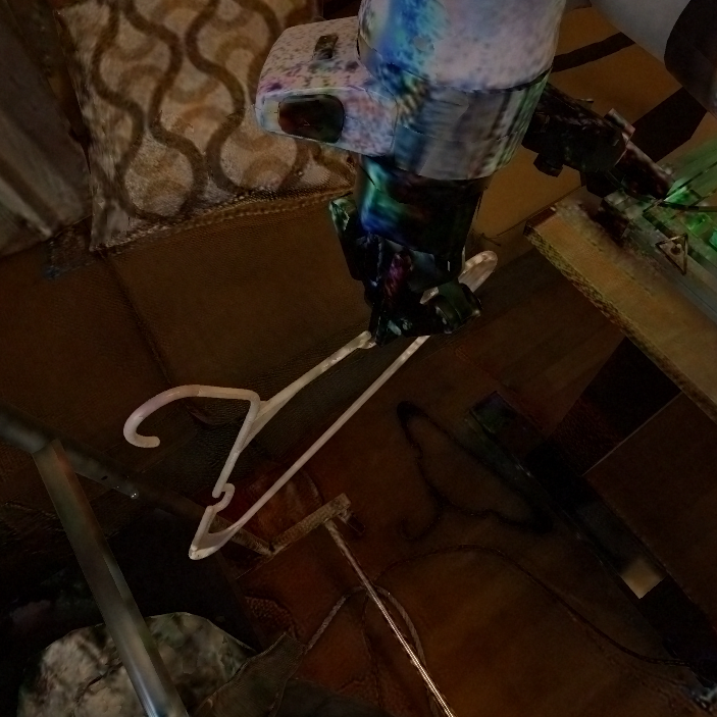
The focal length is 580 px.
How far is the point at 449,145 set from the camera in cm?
25.4

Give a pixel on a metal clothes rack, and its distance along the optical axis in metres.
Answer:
(11, 425), 0.377 metres

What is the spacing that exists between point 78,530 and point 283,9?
2.821 ft

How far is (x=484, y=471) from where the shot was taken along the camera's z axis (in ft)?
4.12

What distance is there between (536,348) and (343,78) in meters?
1.20

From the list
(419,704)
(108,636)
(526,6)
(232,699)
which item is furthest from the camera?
(419,704)

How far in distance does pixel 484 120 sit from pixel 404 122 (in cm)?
3.4

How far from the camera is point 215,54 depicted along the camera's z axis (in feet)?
2.91

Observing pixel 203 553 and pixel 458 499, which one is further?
pixel 458 499

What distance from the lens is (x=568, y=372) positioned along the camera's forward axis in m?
1.33

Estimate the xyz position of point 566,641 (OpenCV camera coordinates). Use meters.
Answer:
(0.397, 0.538, 1.111)

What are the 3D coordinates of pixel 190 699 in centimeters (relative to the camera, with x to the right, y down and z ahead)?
(-19.0, 38.5, 65.4)

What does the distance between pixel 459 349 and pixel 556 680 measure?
701 millimetres

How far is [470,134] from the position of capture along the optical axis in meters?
0.25

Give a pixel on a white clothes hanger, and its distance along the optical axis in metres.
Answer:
(257,411), 0.402 metres

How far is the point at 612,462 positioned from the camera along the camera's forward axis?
1243 mm

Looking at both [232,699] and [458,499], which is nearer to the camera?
[232,699]

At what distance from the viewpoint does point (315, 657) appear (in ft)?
3.72

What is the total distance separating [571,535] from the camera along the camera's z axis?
3.897 ft
